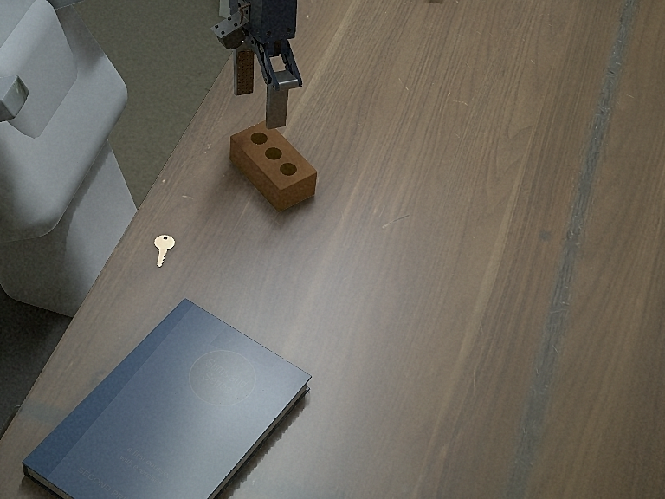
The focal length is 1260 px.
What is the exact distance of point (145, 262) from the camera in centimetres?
136.2

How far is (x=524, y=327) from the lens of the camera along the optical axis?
135.5cm

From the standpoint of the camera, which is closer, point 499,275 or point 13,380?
point 499,275

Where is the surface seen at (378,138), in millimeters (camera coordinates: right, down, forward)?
(56, -135, 1521)

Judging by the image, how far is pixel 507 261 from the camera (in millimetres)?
1414

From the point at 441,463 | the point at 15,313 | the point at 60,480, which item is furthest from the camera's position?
the point at 15,313

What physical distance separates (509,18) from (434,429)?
2.195 ft

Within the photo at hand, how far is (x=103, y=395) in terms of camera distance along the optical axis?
121.9cm

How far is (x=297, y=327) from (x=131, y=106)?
1.53 m

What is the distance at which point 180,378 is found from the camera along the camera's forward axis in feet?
4.07

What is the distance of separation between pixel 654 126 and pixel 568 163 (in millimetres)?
142

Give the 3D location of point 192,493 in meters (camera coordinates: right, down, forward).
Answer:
(-0.129, 0.225, 1.161)

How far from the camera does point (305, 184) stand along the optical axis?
1.42 metres

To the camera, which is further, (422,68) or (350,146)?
(422,68)

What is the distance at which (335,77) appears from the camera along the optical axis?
158.3 centimetres

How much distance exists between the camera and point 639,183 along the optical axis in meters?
1.52

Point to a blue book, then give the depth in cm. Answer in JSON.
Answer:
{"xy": [227, 410], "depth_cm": 122.2}

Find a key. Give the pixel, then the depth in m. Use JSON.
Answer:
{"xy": [168, 243], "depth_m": 1.379}

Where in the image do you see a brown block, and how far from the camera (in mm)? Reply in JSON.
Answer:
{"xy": [280, 159], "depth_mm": 1426}

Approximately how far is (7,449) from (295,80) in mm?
471
